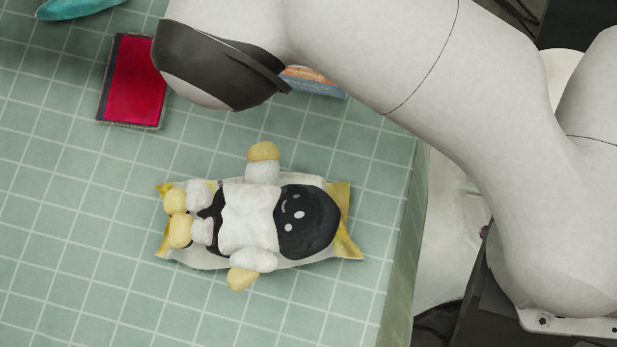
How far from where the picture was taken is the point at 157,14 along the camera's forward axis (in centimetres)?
128.0

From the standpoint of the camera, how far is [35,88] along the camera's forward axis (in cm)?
126.6

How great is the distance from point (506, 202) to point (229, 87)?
23.1 cm

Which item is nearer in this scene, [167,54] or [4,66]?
[167,54]

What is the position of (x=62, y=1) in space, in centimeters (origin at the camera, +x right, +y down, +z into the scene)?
(-31.0, -21.7, 126.3)

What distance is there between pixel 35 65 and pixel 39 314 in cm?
32.0

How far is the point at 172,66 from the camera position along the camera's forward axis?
77.2 cm

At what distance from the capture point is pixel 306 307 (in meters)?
1.156

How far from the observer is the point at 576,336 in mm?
1107

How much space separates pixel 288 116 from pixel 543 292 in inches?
20.48

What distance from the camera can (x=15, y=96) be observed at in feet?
4.150

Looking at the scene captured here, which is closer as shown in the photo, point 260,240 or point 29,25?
point 260,240

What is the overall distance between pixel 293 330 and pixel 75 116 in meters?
0.385

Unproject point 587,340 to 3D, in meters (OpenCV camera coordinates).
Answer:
(0.309, 0.185, 1.108)

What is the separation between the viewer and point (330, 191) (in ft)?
3.845

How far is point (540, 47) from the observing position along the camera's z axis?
5.407ft

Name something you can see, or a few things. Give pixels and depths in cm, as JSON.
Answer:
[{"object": "flat red rectangular box", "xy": [133, 90], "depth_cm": 123.9}]

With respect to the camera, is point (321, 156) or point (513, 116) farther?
point (321, 156)
